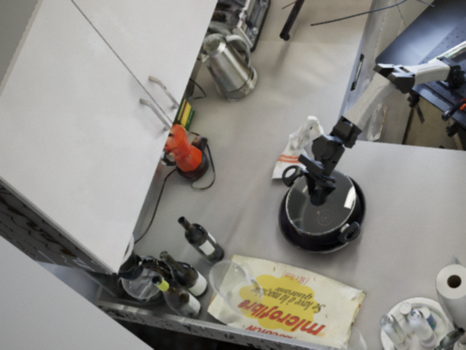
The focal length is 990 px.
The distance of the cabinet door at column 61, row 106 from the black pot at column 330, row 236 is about 107 cm.
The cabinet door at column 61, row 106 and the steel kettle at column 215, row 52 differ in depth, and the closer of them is the cabinet door.
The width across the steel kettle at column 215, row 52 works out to 18 cm.
